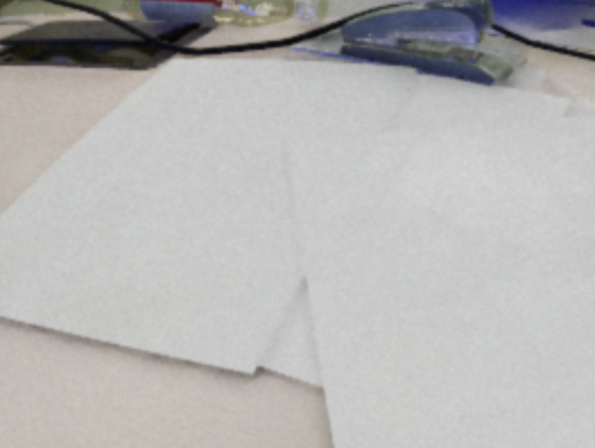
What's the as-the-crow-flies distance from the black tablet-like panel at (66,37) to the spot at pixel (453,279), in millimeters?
495
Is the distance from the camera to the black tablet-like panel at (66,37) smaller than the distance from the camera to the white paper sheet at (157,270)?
No.
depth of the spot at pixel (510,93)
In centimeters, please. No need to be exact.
42
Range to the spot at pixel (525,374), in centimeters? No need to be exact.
23
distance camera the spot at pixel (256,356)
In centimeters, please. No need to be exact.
26
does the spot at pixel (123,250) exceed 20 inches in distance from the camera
No.
